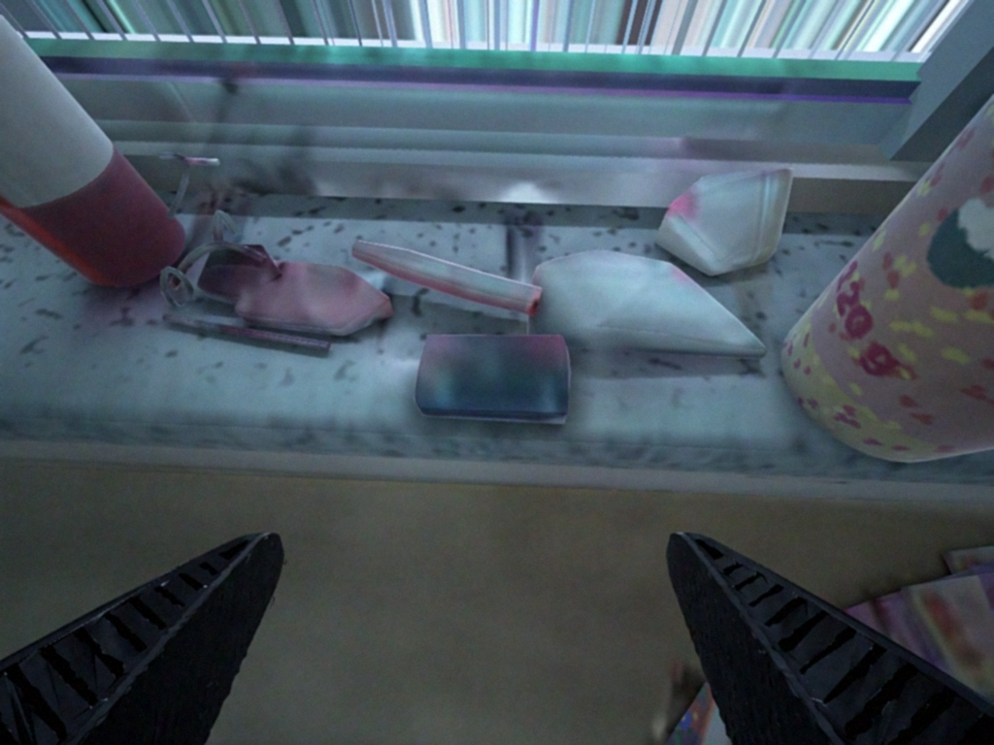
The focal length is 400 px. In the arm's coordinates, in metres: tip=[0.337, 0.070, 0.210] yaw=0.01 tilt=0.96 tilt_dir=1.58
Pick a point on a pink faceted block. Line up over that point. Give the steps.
Pink faceted block: at (248, 287)
Spot straight below the gripper: (490, 562)
Offset right in the picture ≈ -0.102 m
Offset up in the picture ≈ 0.097 m
Picture right, in the arm's axes = (cos(yaw), sin(yaw)) = (cos(0.01), sin(0.01)) = (1.000, 0.010)
Picture up, in the arm's axes = (-sin(yaw), cos(yaw)) = (-0.010, 1.000)
Move = offset right × picture right + offset up × picture up = -0.102 × (1.000, 0.010) + 0.097 × (-0.010, 1.000) = (-0.103, 0.096) m
New position = tip + move = (0.337, 0.070) + (-0.103, 0.096) = (0.234, 0.166) m
Distance to move = √((-0.103)² + 0.096²) = 0.141 m
Already lined up (within 0.02 m)? 0.141 ≥ 0.02, so no
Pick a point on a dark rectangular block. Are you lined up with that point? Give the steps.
Dark rectangular block: at (477, 382)
Spot straight below the gripper: (490, 562)
Offset right in the picture ≈ -0.002 m
Offset up in the picture ≈ 0.050 m
Picture right, in the arm's axes = (cos(yaw), sin(yaw)) = (cos(0.01), sin(0.01)) = (1.000, 0.010)
Picture up, in the arm's axes = (-sin(yaw), cos(yaw)) = (-0.010, 1.000)
Move = offset right × picture right + offset up × picture up = -0.002 × (1.000, 0.010) + 0.050 × (-0.010, 1.000) = (-0.003, 0.050) m
New position = tip + move = (0.337, 0.070) + (-0.003, 0.050) = (0.334, 0.120) m
Distance to move = √((-0.003)² + 0.050²) = 0.050 m
Lined up (within 0.02 m)? 0.050 ≥ 0.02, so no
